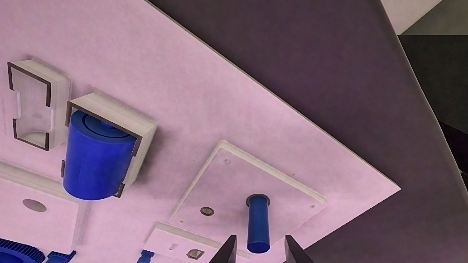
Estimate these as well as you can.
How far is the large blue gear beyond where the jaws currently end, along the gripper axis? In the gripper's forward direction, the gap from the tips to the large blue gear measures 45 mm.
Along the direction of approach, how far does the spot at (318, 19) lie ahead of the tips? In the gripper's forward direction, the gap from the tips to the spot at (318, 19) measures 29 mm.
From the tips of the fingers, how far forward along the approach axis is the spot at (84, 18)? The approach depth from the fingertips to the spot at (84, 18) is about 19 mm.
Left of the end effector or right of it, where's the large blue gear? Relative to the end effector, the large blue gear falls on the left.
